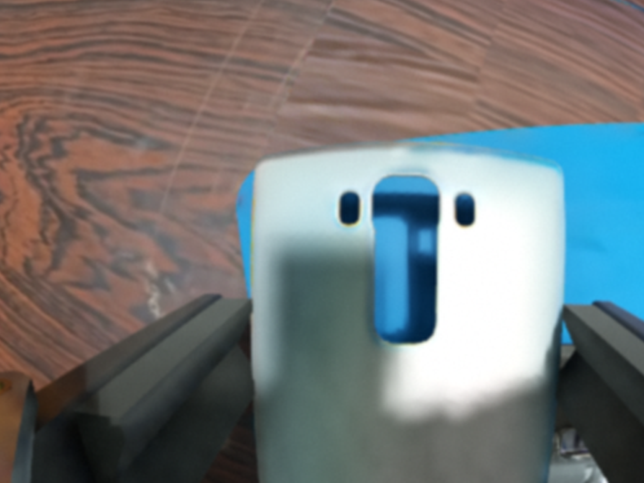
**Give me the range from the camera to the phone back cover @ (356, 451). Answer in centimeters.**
Along the camera's viewing axis, the phone back cover @ (356, 451) is 9.1 centimeters out.

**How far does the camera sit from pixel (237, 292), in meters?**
Along the camera's viewing axis, pixel (237, 292) is 0.155 meters out.

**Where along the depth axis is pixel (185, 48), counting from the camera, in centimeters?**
From the viewpoint of this photo, pixel (185, 48) is 16.6 centimeters away.

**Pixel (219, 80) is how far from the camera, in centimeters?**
The camera is separated from pixel (219, 80) by 16.2 centimeters.

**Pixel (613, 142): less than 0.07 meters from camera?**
nope

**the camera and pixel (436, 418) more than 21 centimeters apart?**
nope

